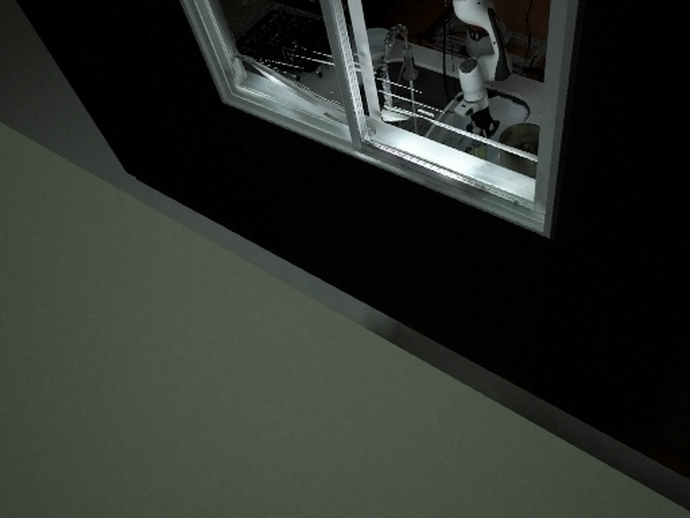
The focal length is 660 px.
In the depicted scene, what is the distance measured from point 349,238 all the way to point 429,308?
1.490 ft

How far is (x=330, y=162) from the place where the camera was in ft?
7.92

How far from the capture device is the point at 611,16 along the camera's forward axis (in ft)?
4.26

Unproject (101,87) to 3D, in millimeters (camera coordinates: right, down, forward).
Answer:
(-1206, -852, 3265)

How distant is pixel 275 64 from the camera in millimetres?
2863

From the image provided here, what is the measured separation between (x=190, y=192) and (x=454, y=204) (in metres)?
1.92

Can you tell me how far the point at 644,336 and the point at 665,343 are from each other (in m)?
0.06

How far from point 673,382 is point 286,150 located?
5.184 feet

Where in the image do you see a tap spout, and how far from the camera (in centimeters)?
(410,62), 241.6 centimeters

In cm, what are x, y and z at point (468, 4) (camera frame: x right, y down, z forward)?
(43.6, -89.9, 233.0)

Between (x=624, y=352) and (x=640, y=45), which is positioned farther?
(x=624, y=352)

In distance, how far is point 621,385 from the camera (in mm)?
2308

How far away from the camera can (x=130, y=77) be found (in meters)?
2.96

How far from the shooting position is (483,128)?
8.363 feet

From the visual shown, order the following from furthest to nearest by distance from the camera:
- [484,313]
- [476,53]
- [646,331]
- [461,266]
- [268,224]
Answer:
[268,224] → [476,53] → [484,313] → [461,266] → [646,331]

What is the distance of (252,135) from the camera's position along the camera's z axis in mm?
2641

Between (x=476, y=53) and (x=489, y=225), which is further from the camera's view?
(x=476, y=53)

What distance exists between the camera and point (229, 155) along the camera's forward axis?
292.5 cm
